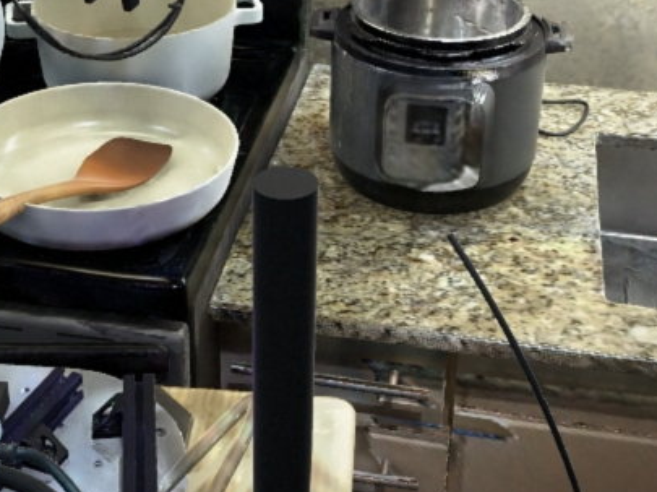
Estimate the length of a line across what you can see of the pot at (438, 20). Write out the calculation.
Real span ≈ 19.7 cm
Opposite edges: (355, 13), (532, 13)
Apparent span = 532 - 355 = 177 px
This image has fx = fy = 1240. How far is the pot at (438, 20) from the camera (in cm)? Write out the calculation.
Depth = focal length · real span / apparent span = 1240 · 19.7 / 177 = 138.0 cm
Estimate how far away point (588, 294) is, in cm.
125.6
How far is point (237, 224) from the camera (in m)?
1.377
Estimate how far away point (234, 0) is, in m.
1.501
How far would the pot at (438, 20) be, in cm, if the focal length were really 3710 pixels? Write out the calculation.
Depth = focal length · real span / apparent span = 3710 · 19.7 / 177 = 412.9 cm
